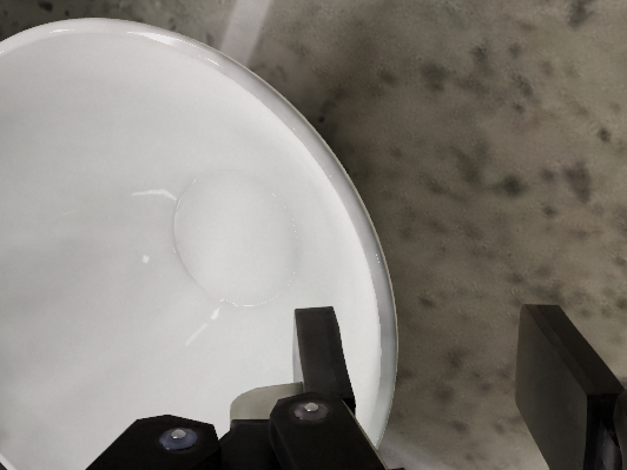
Question: How far does point (431, 204) lie from the point of view of this shot? [cm] Roughly is fine.
Answer: 23 centimetres.

Question: Of point (156, 103) and point (116, 448), which is a longer way from the camera?
Answer: Point (156, 103).

Question: Compute the depth of point (12, 232) in camera coordinates. [cm] Roughly is fine.
Answer: 23 centimetres.

Question: Estimate the true distance between point (156, 103) and point (457, 5). [cm] Roughly is fine.
Answer: 8 centimetres.

Question: Work out how far point (437, 15) is from the camera's viewpoint. [cm] Roughly is fine.
Answer: 21 centimetres.

Question: point (288, 91) further than 50 centimetres from cam
True or false?
Answer: False.

Question: is point (457, 5) further away than 30 centimetres from cam
True or false?
Answer: False.

